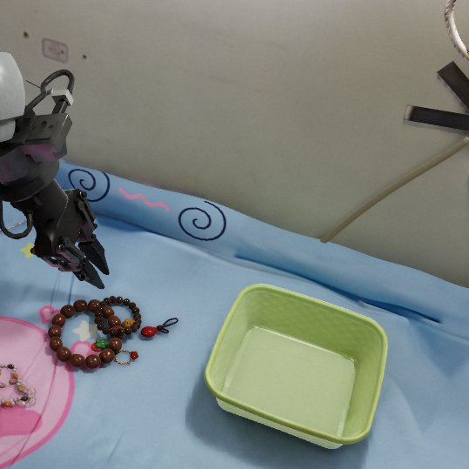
camera-to-green plastic basket @ (x=288, y=351) distance = 32.7 in
true width of the green plastic basket @ (x=288, y=351) = 7.3 in
